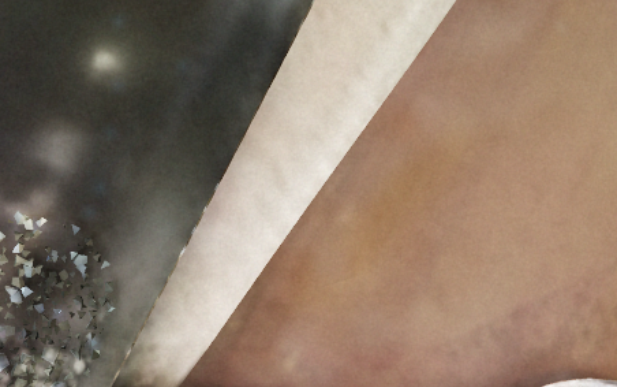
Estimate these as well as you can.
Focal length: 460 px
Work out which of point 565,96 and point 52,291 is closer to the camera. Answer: Point 52,291.
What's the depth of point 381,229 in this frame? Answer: 17.3 centimetres.
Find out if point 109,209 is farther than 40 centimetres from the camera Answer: No.
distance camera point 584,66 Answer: 19.9 centimetres.
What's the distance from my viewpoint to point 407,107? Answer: 18.4 centimetres.
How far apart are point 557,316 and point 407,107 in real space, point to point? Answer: 9.2 centimetres.
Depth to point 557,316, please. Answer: 17.7 centimetres.
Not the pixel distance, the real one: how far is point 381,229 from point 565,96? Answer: 8.8 centimetres.
